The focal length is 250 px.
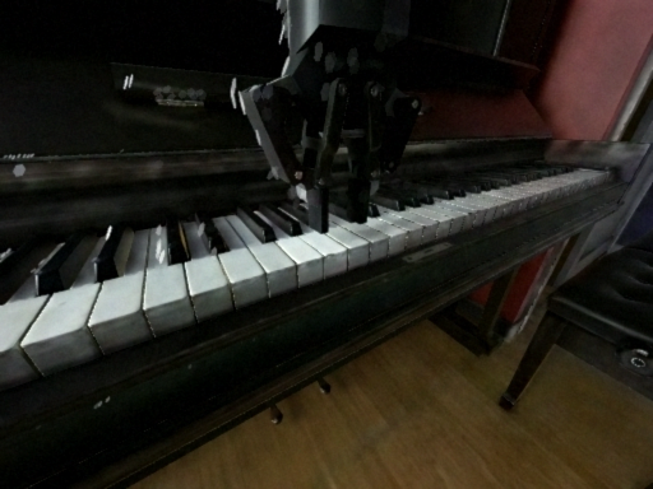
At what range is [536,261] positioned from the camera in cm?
93.7

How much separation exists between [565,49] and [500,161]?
21.47 inches

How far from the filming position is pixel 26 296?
148mm

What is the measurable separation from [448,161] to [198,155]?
43.3cm

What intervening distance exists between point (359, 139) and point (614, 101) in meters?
0.985

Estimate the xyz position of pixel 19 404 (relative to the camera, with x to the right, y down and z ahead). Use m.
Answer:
(-0.139, 0.072, 0.111)

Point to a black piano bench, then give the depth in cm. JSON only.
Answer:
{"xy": [608, 318], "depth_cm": 53.5}

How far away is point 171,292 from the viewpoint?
0.150 metres

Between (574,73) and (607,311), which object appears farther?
(574,73)

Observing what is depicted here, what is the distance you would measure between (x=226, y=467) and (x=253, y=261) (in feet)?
2.613

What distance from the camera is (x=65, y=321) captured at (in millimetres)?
128

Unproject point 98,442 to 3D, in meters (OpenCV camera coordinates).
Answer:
(-0.116, 0.101, 0.126)

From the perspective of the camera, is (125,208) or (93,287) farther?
(125,208)

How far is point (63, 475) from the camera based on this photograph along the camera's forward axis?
12.2cm

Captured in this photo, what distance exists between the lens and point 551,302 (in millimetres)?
617

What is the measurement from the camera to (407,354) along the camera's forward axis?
99.9 cm

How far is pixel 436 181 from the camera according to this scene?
42.4cm
